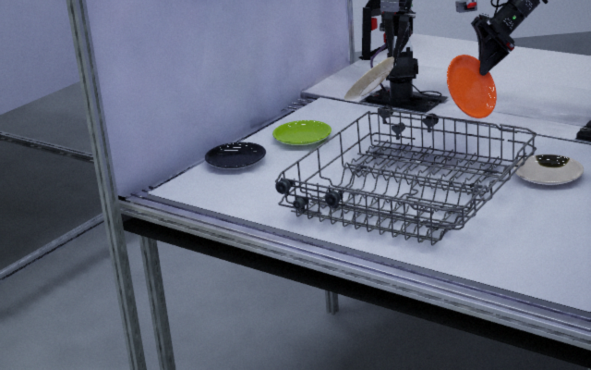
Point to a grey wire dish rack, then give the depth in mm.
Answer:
(333, 197), 2067 mm

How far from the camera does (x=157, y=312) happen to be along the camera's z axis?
2.502 m

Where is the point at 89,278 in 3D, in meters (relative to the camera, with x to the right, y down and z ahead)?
(-0.731, 0.332, 3.557)

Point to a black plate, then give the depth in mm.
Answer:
(220,154), 2514 mm

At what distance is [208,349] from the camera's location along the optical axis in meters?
3.101

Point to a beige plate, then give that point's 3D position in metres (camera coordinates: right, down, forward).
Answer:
(548, 173), at (0.575, -0.026, 2.278)

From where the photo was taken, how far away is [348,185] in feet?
7.548

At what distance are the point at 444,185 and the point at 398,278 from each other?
385 millimetres

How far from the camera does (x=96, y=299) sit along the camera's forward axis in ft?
11.237

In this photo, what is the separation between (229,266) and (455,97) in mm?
1513

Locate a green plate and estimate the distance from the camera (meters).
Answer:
(300, 134), 2.601 meters

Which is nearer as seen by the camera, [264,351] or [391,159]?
[391,159]

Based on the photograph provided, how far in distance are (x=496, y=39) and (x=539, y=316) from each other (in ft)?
2.440

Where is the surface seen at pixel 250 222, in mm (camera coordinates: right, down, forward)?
(-97, 81, 2184)

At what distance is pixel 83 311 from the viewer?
3.360 m

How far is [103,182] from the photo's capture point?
2288 millimetres

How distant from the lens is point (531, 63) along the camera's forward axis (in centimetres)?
296.6

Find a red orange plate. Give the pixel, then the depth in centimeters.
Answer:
(478, 88), 230.9 centimeters

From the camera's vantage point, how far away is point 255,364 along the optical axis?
3007mm

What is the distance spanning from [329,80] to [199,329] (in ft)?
2.961

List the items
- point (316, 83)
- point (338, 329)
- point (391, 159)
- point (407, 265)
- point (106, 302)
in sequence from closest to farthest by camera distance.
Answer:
point (407, 265), point (391, 159), point (316, 83), point (338, 329), point (106, 302)

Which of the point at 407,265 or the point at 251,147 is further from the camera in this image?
the point at 251,147
